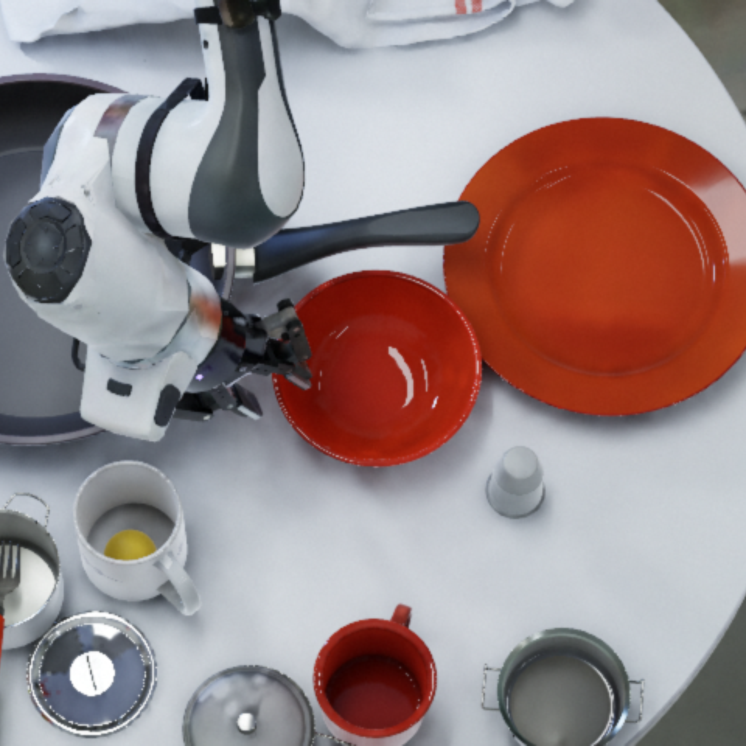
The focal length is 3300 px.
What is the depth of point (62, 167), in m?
2.262
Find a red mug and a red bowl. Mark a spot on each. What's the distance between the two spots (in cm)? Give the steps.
Red mug: at (379, 683), depth ~ 251.4 cm
Red bowl: at (358, 334), depth ~ 260.5 cm
Gap across the image ~ 26.7 cm
Depth gap = 260.5 - 251.4 = 9.1 cm
Total distance = sqrt(gap across the image**2 + depth gap**2) = sqrt(26.7**2 + 9.1**2) = 28.2 cm
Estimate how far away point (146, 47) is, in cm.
270.0
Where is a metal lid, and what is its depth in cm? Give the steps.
Location: (108, 686)
Opposite edges: (26, 674), (158, 674)
Span in the image = 158 - 26 = 132 px
True span ~ 10.0 cm
Depth = focal length * true span / span in the image = 3300 * 10.0 / 132 = 250.0 cm
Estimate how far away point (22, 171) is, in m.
2.655
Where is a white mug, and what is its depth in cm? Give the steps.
Location: (106, 488)
Opposite edges: (80, 552), (184, 532)
Span in the image = sqrt((184 - 80)**2 + (552 - 532)**2) = 106 px
True span ~ 7.9 cm
Depth = focal length * true span / span in the image = 3300 * 7.9 / 106 = 245.9 cm
